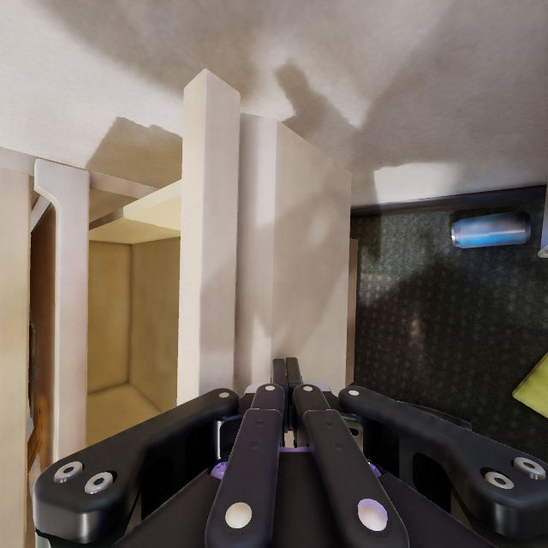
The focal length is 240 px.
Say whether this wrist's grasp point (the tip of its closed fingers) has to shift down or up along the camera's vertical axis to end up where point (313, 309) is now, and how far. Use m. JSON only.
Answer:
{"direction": "up", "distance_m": 0.035}

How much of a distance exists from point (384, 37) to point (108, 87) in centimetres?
25.4

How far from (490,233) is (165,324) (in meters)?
0.655

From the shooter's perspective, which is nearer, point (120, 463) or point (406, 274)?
point (120, 463)

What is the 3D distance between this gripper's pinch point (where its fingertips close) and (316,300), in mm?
60

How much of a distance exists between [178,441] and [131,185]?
27.3 cm

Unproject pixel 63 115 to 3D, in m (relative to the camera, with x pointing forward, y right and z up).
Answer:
(0.300, -0.257, 0.194)

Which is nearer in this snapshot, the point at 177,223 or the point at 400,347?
the point at 177,223

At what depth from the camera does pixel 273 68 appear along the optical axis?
0.207 m

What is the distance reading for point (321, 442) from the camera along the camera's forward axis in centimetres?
6.4

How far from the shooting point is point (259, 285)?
143 mm

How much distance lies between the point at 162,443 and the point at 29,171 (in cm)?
26.2

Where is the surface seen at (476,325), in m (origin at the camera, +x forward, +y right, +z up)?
(0.560, 0.464, -0.119)

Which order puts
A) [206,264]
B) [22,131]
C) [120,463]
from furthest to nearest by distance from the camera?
[22,131], [206,264], [120,463]

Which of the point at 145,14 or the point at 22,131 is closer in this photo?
the point at 145,14

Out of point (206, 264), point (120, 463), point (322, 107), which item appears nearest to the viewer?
point (120, 463)

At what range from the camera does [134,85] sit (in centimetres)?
23.8

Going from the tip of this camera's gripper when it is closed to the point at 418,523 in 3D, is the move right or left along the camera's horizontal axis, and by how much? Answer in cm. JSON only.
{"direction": "right", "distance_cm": 2.3}

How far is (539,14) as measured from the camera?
0.152m

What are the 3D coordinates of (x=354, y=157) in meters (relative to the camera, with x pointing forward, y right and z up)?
(0.362, 0.120, 0.173)

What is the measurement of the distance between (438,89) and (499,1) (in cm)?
7.4

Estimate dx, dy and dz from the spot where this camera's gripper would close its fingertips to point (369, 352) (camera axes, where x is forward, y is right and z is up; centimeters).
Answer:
(57.7, 27.6, -17.1)

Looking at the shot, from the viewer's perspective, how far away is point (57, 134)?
35.2 cm

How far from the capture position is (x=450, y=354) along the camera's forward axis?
0.592 metres

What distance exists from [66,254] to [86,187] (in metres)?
0.064

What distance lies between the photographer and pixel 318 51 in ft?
0.616

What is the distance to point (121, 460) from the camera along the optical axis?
2.48 inches
